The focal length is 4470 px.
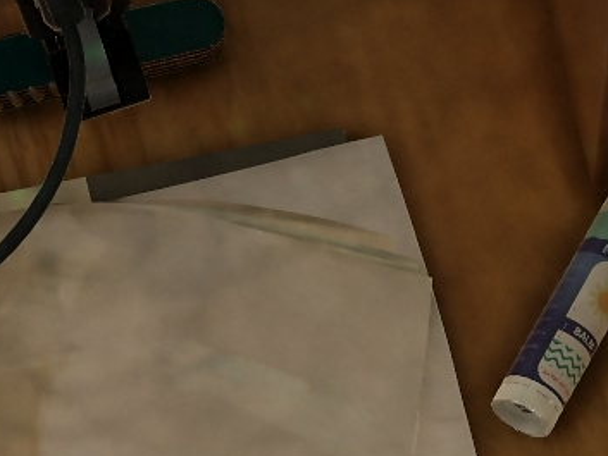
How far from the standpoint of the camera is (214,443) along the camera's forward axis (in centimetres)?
142.9

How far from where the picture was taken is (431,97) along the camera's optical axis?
1500mm

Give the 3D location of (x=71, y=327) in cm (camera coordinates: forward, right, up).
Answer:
(144.5, -7.5, -3.2)

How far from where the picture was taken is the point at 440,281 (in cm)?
146.9

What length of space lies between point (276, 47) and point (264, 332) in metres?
0.111

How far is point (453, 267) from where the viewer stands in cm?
147.1

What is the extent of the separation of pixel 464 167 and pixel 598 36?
8.7cm

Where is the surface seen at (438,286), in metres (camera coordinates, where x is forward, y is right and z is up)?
(1.468, 0.044, -0.019)

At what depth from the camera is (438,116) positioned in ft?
4.910

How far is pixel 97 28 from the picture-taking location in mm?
1443

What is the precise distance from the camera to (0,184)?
4.850 ft

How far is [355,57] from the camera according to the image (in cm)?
150.5

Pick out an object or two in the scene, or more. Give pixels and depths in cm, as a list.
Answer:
- grey folder (181, 171): 147.6 cm

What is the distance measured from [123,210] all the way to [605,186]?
16.0 centimetres

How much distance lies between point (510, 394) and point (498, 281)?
54 millimetres
